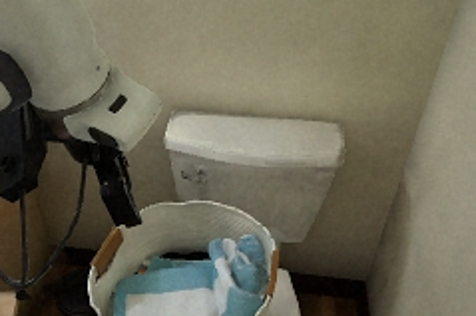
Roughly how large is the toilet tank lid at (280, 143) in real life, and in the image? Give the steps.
Actual size ≈ 48.2 cm
Edge pixels: (165, 134), (344, 148)
Size in the image = sqrt((344 - 165)^2 + (148 - 134)^2) = 180 px
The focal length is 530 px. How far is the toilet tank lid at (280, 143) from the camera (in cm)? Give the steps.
Distance = focal length * actual size / size in the image = 530 * 48.2 / 180 = 141.9 cm
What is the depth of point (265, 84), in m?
1.470
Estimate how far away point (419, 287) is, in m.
1.345
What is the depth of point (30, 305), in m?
1.998
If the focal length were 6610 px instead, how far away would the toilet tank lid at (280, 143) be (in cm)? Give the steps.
Distance = focal length * actual size / size in the image = 6610 * 48.2 / 180 = 1770.0 cm
